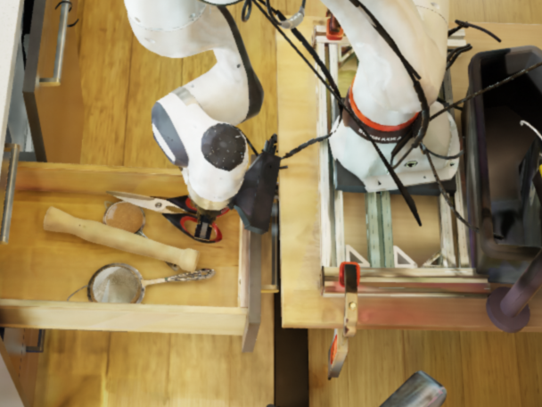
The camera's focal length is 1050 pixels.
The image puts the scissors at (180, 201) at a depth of 1.87 metres.
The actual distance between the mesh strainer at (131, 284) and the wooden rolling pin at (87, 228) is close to 0.13 metres.
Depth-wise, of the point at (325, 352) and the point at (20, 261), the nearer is the point at (20, 261).
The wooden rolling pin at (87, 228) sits 1.84 metres from the camera.
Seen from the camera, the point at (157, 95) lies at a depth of 2.72 metres.
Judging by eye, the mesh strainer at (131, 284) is 1.80 metres from the camera.
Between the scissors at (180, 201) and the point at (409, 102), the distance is 0.59 metres.
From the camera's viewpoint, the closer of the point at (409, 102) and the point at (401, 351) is the point at (409, 102).
